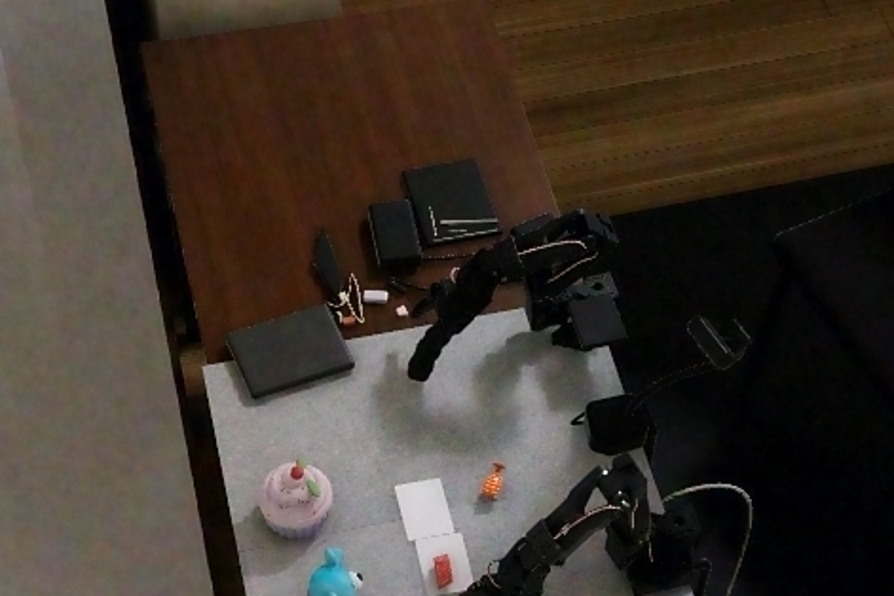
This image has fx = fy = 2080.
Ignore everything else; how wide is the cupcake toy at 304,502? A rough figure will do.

0.1 m.

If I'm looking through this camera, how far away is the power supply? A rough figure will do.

3.0 m.

